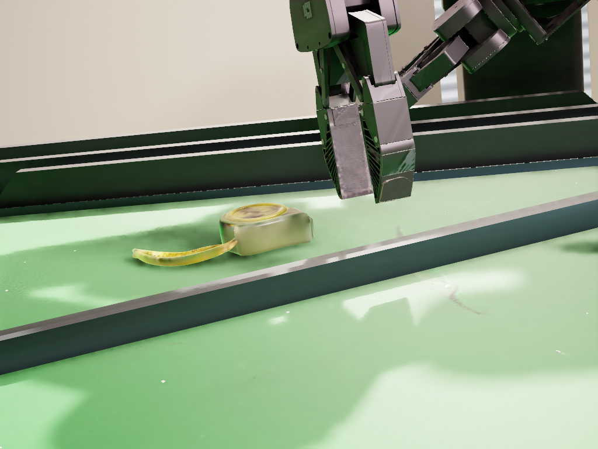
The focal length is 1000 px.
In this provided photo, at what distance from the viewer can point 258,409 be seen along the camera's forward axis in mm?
545

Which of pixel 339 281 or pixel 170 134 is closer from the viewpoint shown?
pixel 339 281

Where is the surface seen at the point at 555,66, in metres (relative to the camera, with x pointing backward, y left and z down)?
(-1.237, -0.317, -0.195)

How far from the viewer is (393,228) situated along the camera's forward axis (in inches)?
32.57

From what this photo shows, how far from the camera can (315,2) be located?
690 mm

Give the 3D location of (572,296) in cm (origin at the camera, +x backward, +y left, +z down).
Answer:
(-64.4, -17.6, 4.6)

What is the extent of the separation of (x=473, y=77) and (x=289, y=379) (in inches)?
29.94

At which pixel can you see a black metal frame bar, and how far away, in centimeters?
(113,323), 65.0 centimeters

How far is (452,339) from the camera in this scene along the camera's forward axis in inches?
23.70

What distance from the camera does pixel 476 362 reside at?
0.57 metres

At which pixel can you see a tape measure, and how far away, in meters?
(258, 219), 0.803 meters

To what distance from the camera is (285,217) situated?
80.6 cm

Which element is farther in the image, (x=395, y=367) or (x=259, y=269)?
(x=259, y=269)

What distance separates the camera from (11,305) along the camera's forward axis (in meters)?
0.76

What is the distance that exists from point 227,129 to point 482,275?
0.49 meters

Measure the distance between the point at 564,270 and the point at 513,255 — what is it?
5.0 cm

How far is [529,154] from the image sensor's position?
0.95m

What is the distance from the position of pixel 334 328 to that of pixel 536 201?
0.29m
